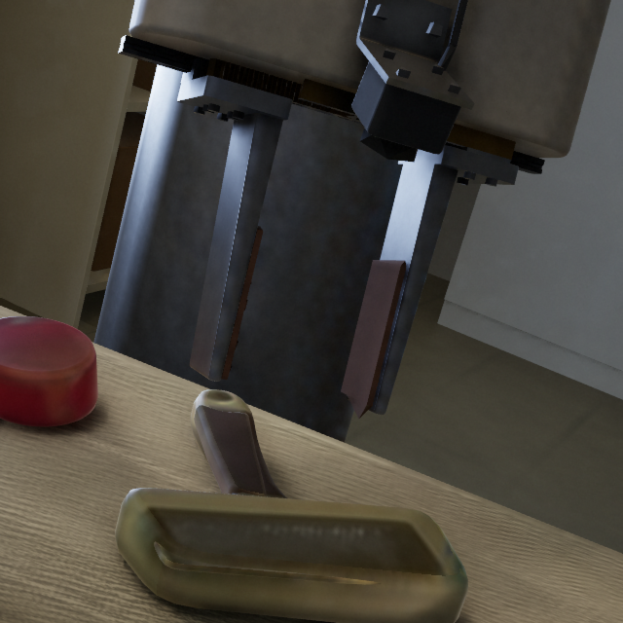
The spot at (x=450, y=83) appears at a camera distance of 35 centimeters.
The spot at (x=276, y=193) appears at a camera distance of 60 centimeters.
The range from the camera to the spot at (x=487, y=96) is 38 centimeters.
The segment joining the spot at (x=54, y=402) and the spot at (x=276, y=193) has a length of 21 centimeters.
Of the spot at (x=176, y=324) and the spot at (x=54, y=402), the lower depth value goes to the spot at (x=54, y=402).
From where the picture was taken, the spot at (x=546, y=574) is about 42 centimeters away.
